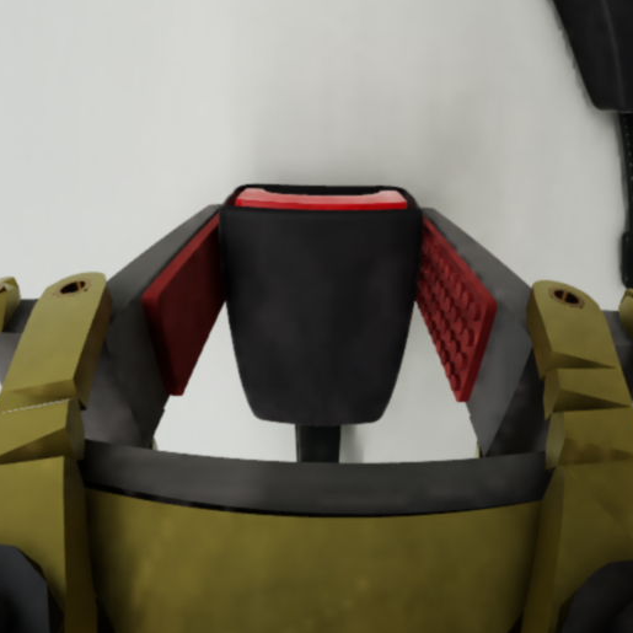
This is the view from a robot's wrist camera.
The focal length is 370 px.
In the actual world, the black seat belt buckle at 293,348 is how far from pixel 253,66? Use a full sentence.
The distance separating the black seat belt buckle at 293,348 and pixel 253,66 is roughly 9.6 cm.
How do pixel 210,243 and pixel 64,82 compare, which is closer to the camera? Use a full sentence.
Between pixel 210,243 and pixel 64,82, the one that comes first in depth is pixel 210,243.
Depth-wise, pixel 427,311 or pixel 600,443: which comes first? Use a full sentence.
Looking at pixel 427,311 and pixel 600,443, the camera sits closer to pixel 600,443.
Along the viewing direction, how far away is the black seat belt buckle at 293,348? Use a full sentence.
The camera is separated from the black seat belt buckle at 293,348 by 9.8 cm.
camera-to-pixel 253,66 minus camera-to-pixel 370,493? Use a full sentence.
Depth-wise, pixel 253,66 exceeds pixel 370,493 by 8.2 cm.
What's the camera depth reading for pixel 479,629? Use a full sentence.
From the lens, pixel 479,629 is about 1.6 cm away.
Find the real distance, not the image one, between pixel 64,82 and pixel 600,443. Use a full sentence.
The real-world distance between pixel 64,82 and pixel 600,443 is approximately 18.2 cm.
